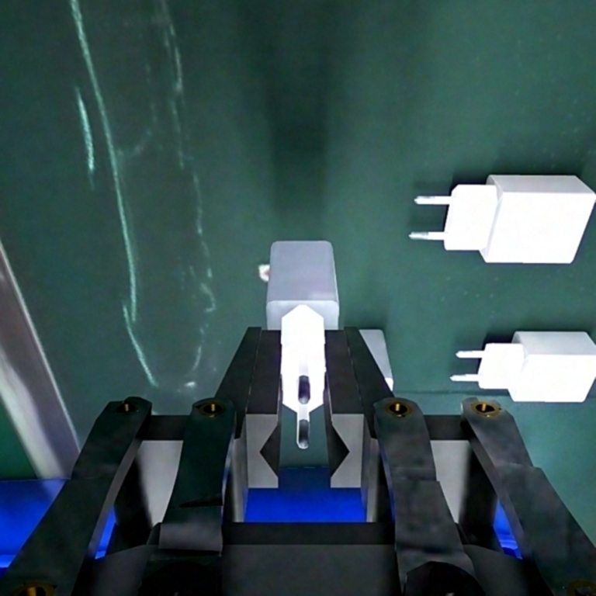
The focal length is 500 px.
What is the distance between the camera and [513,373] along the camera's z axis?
0.986 feet

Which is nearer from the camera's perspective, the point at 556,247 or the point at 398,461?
the point at 398,461

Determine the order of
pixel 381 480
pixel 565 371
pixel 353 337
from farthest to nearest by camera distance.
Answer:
pixel 565 371, pixel 353 337, pixel 381 480

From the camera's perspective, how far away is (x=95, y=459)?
3.72 inches

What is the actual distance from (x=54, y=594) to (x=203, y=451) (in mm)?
35

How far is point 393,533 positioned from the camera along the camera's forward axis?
0.083m

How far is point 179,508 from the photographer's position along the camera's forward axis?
82 mm

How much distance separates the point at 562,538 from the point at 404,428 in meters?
0.035

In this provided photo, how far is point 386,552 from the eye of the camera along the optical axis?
79mm

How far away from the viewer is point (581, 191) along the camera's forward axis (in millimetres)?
231

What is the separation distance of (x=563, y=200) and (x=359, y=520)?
23.8cm

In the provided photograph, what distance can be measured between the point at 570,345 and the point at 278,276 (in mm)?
203

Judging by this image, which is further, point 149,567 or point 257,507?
point 257,507

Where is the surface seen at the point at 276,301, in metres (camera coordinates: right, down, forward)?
(-0.007, 0.001, 0.170)

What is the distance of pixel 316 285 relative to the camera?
0.177 m

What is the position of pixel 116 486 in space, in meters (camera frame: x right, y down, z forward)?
(-0.033, 0.034, 0.091)

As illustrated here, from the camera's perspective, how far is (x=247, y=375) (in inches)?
5.44

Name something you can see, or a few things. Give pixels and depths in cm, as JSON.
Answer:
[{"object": "white charger", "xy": [313, 299], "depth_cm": 17.0}]
